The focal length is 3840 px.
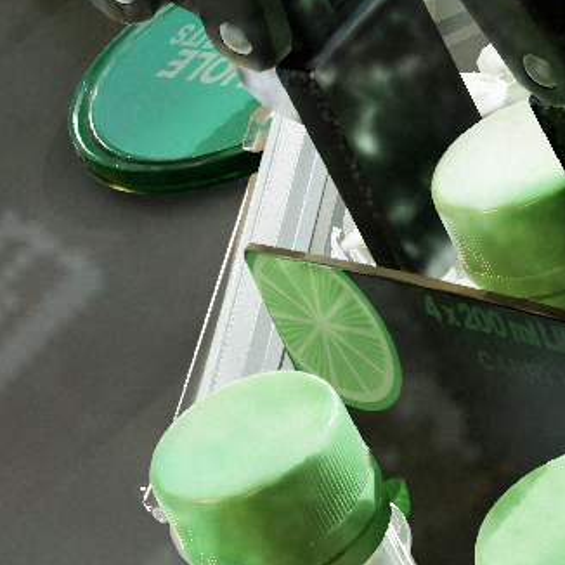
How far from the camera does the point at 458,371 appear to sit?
1.570 ft

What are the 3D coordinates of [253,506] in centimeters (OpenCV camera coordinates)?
(-0.3, 2.6, 45.3)

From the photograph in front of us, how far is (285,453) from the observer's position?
1.494 ft

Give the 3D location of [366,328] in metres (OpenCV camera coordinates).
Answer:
(0.011, 0.006, 0.488)

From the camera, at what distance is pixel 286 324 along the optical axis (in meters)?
0.502

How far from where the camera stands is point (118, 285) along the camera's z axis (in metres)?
0.842

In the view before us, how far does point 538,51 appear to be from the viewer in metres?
0.445

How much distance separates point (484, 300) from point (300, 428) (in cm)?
2.8

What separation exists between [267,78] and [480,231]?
0.037 meters

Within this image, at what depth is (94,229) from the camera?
0.865 meters

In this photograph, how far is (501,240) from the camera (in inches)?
18.93

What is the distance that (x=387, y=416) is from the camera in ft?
1.636

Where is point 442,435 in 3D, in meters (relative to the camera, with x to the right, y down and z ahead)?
(0.021, 0.020, 0.491)

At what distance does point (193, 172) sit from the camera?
85.6cm

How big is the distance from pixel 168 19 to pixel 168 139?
55 mm

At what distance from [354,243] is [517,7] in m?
0.278
